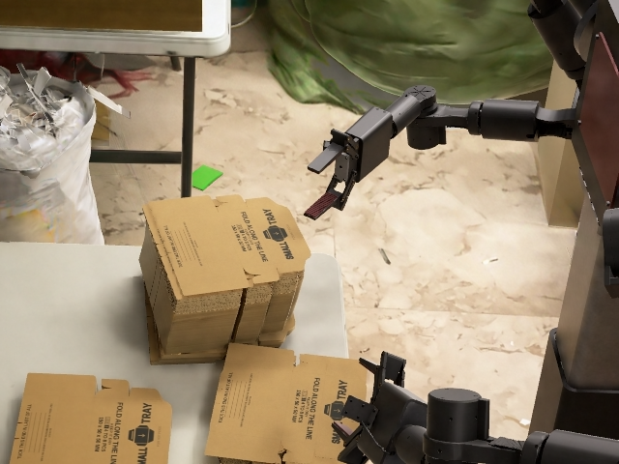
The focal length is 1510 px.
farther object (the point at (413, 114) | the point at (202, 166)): the point at (202, 166)
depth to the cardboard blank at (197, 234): 239 centimetres
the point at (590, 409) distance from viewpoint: 236 centimetres
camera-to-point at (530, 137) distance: 261 centimetres
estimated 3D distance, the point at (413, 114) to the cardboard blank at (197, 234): 48 centimetres
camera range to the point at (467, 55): 422 centimetres
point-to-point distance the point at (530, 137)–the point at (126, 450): 92 centimetres
